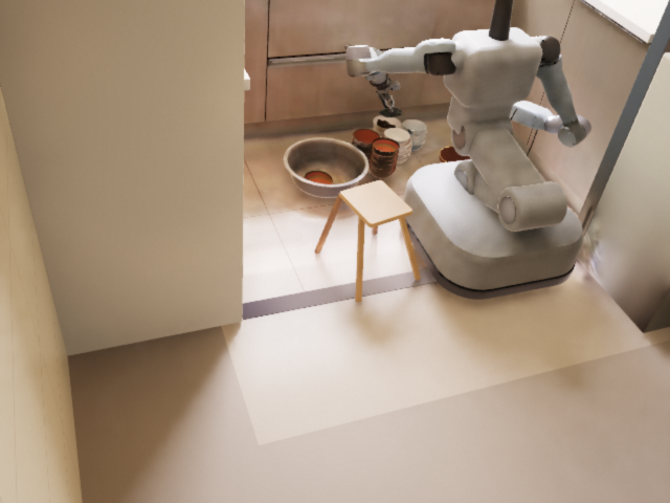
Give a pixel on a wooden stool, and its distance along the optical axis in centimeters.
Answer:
(378, 202), 247.0 centimeters

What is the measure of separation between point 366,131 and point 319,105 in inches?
10.66

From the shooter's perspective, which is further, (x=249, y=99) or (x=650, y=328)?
(x=249, y=99)

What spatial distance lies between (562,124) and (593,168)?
26.1 cm

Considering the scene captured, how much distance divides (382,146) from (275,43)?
0.638m

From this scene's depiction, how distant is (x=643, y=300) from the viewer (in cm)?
250.7

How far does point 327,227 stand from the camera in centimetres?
260.8

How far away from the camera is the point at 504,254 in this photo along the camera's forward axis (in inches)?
95.43

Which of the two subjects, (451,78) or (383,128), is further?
(383,128)

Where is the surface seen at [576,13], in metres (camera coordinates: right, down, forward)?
(0.979, -0.966, 2.800)

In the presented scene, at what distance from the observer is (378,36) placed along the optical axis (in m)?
3.097

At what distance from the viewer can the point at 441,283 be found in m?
2.553

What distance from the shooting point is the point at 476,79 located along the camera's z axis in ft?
7.956

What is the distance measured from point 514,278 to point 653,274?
47.9 cm

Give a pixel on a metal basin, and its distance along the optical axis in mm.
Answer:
(329, 150), 3135 mm

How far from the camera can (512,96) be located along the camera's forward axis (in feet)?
8.314

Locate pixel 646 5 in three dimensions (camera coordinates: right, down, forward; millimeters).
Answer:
(1191, -938, 2639)

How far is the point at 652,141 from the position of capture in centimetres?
234.6

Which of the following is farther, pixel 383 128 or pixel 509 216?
pixel 383 128
